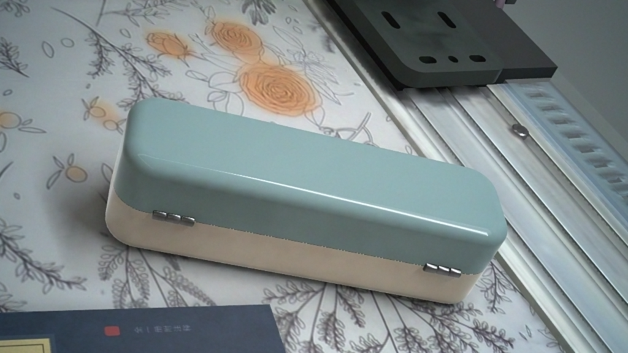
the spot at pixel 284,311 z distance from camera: 13 in
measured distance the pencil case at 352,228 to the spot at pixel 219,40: 6 in
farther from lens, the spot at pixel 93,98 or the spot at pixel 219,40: The spot at pixel 219,40
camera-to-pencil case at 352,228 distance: 13 in
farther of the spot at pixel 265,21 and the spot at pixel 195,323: The spot at pixel 265,21
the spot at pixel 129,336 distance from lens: 11 in
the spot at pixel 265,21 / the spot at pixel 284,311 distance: 8 in
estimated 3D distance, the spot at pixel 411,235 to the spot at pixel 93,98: 6 in
